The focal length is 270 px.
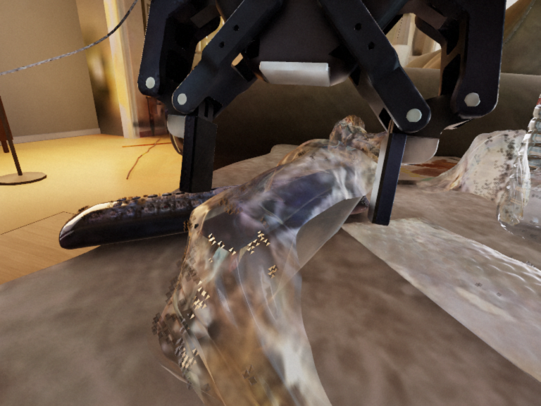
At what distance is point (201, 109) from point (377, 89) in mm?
82

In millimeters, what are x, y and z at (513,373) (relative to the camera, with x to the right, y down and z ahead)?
(91, 64, 100)

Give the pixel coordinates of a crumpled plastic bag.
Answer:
[482, 167]

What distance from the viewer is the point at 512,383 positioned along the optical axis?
9.6cm

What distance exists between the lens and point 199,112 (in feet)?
0.430

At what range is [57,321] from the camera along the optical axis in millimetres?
112

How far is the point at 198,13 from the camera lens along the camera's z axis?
0.129 metres

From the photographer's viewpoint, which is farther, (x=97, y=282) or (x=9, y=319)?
(x=97, y=282)

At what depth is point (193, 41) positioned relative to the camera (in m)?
0.145

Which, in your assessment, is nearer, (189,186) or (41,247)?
(189,186)

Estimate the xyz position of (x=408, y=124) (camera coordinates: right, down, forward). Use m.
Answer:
(0.053, -0.030, 0.102)

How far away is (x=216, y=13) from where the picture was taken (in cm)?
13.3

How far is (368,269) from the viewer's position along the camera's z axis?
0.157 meters

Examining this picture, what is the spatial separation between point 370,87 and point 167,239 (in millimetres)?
147

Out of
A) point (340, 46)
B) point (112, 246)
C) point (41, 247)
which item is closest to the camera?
point (340, 46)

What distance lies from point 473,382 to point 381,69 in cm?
11.9

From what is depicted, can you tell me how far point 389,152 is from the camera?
0.107m

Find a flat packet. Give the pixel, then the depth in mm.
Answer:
[416, 245], 165 mm

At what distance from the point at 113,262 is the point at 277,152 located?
1.173ft
